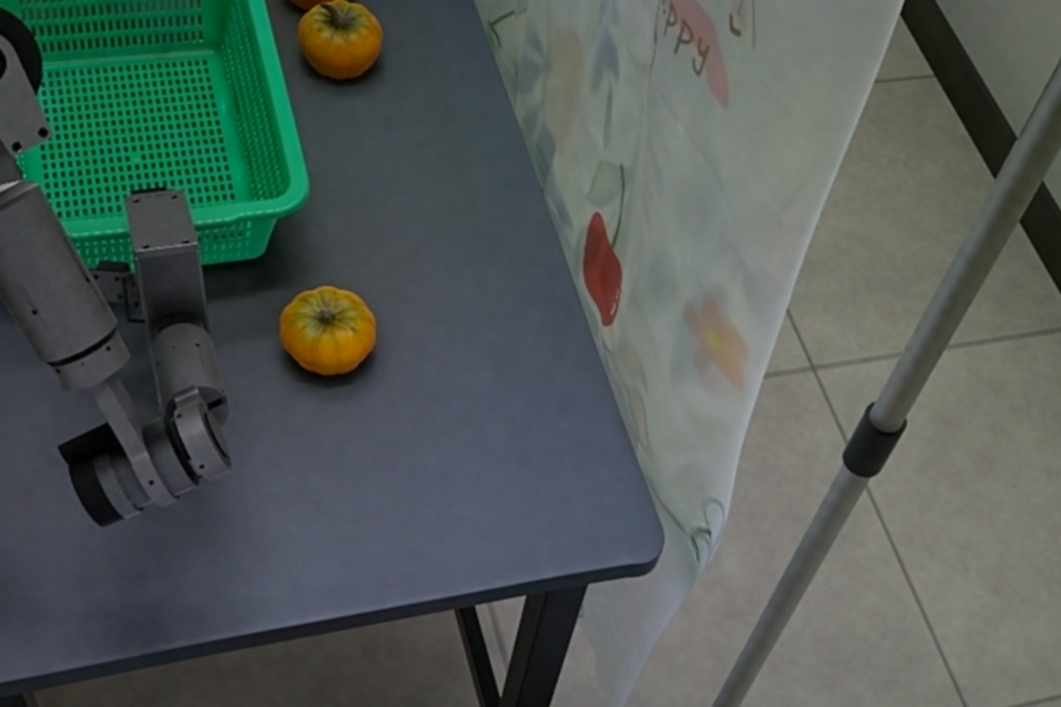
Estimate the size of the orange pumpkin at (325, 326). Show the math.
Actual size ≈ 7.9 cm
Edge pixels: (295, 296), (360, 361)
Size in pixels = √((360 - 295)² + (361 - 296)²) = 92 px
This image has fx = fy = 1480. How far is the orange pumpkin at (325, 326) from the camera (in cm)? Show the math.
Depth = focal length × actual size / size in pixels = 1480 × 7.9 / 92 = 127.1 cm
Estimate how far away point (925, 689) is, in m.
2.02
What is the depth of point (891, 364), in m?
2.34
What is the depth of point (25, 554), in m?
1.13
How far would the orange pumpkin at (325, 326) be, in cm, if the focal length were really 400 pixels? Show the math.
Depth = focal length × actual size / size in pixels = 400 × 7.9 / 92 = 34.3 cm
